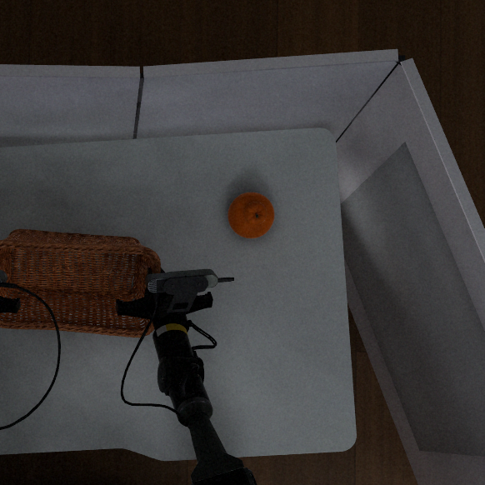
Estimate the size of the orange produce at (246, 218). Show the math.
Real span ≈ 8.3 cm
Opposite edges: (234, 231), (267, 198)
Apparent span = √((267 - 234)² + (231 - 198)²) = 47 px
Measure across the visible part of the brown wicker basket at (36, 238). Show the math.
Real span ≈ 17.6 cm
Opposite edges: (66, 331), (76, 233)
Apparent span = √((76 - 66)² + (331 - 233)²) = 99 px
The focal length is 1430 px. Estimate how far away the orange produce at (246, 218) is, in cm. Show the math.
Depth = focal length × real span / apparent span = 1430 × 8.3 / 47 = 252.5 cm
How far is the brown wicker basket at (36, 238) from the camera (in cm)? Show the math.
Depth = focal length × real span / apparent span = 1430 × 17.6 / 99 = 254.2 cm
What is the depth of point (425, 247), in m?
2.487
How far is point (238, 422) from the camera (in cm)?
259.0
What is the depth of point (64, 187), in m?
2.632
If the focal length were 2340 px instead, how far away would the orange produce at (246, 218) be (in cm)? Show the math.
Depth = focal length × real span / apparent span = 2340 × 8.3 / 47 = 413.2 cm
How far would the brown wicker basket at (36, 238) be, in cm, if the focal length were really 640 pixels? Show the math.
Depth = focal length × real span / apparent span = 640 × 17.6 / 99 = 113.8 cm
